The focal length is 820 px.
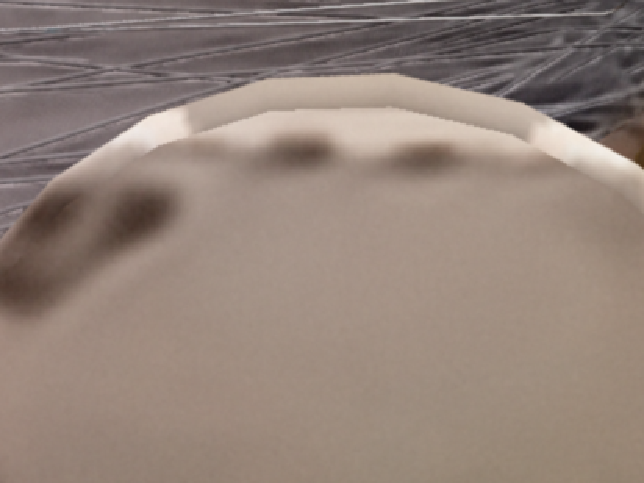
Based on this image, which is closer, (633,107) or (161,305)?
(161,305)

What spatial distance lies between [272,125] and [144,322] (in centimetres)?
2.3

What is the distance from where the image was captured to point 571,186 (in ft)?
0.248

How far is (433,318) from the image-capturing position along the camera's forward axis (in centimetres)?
7.9

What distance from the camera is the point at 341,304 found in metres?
0.079

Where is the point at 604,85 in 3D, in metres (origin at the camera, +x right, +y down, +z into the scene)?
(0.082, -0.046, 0.244)

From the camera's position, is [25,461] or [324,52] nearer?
[25,461]

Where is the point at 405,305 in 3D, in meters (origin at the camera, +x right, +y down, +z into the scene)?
(0.008, 0.006, 0.079)

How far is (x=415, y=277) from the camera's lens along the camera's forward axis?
7.8 cm

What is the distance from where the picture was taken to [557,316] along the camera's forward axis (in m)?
0.078

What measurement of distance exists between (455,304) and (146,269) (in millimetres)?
30

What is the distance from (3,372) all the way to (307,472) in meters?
0.032

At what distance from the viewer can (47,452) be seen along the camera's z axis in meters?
0.084

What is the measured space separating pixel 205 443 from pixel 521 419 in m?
0.031

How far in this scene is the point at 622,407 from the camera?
0.080 m

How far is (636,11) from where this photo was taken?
0.264 meters

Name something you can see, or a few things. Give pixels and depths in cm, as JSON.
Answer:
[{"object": "thin wire", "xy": [436, 19], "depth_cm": 24.0}]
